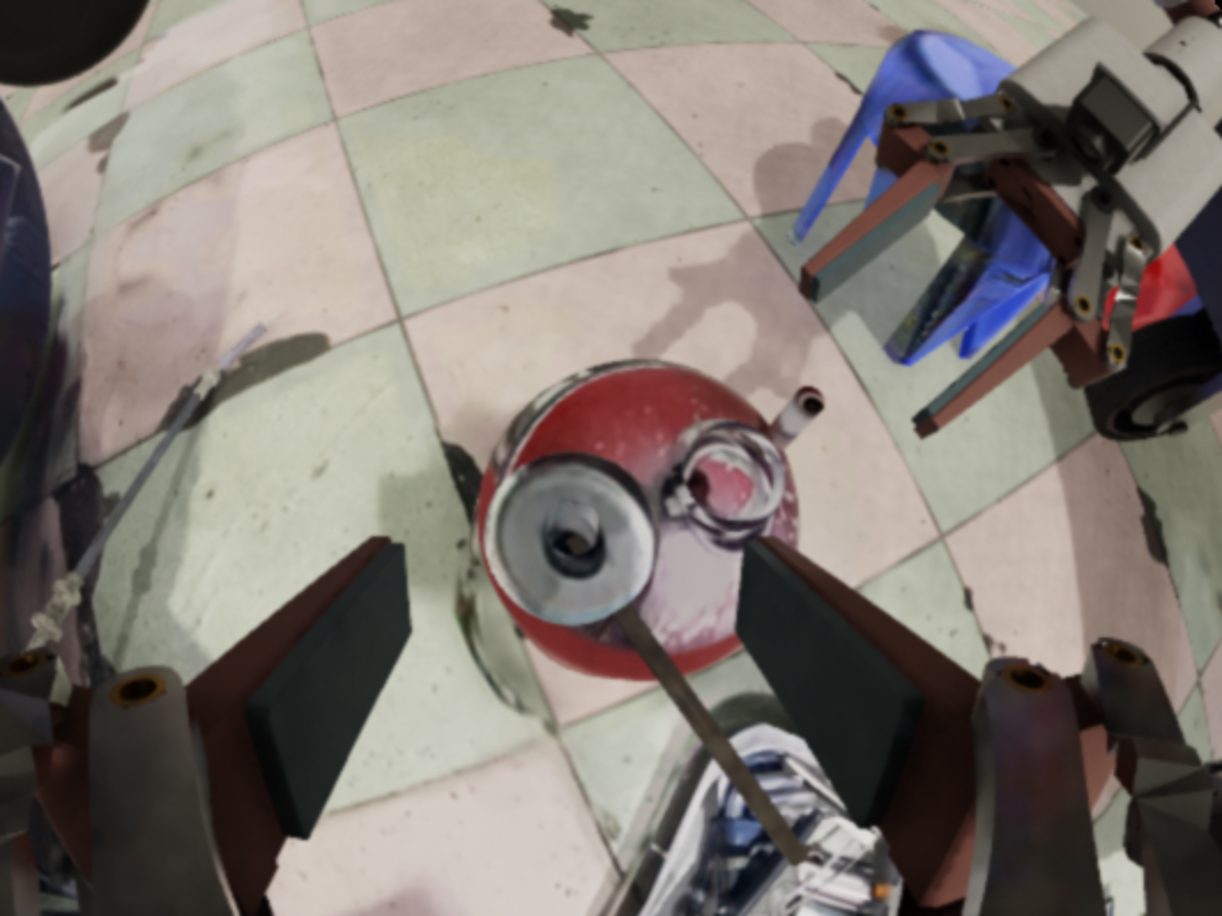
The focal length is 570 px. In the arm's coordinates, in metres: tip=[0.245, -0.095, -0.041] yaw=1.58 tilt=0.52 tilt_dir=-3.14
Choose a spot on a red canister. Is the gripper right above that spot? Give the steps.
Red canister: pixel (569, 502)
Going straight down, the gripper lands at: (572, 586)
Gap right in the image ~ 0.000 m
Gap up in the image ~ 0.020 m
Image right, in the arm's axes = (cos(yaw), sin(yaw)) = (cos(1.58), sin(1.58)) = (-0.009, 1.000)
Image up, in the arm's axes = (-sin(yaw), cos(yaw)) = (-1.000, -0.009)
Move = gap right * image right + gap up * image up = 0.000 * (-0.009, 1.000) + 0.020 * (-1.000, -0.009) = (-0.020, 0.000) m
Target = tip + move = (0.245, -0.095) + (-0.020, 0.000) = (0.225, -0.095) m
Distance to move = sqrt((-0.020)**2 + 0.000**2) = 0.02000 m
Lined up (within 0.02 m)? 0.02000 >= 0.02, so no
